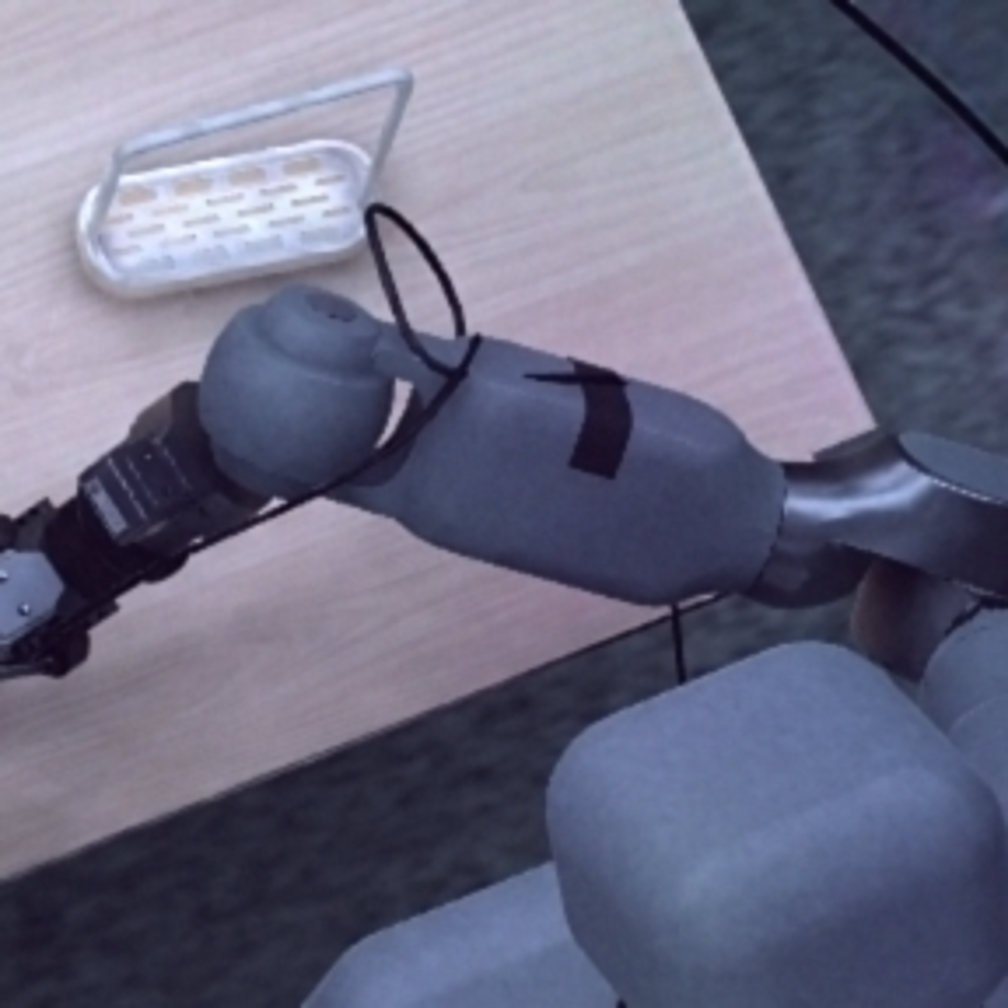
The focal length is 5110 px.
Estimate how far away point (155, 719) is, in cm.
272.2
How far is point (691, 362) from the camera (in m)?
2.809
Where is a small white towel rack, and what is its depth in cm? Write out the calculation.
Pixel: (141, 222)
Opposite edges: (77, 242), (388, 158)
Size in the image = √((388 - 77)² + (242 - 158)²) = 322 px
Real size ≈ 17.4 cm
Depth = focal length × real size / size in the image = 5110 × 17.4 / 322 = 276.1 cm
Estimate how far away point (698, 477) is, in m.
2.509
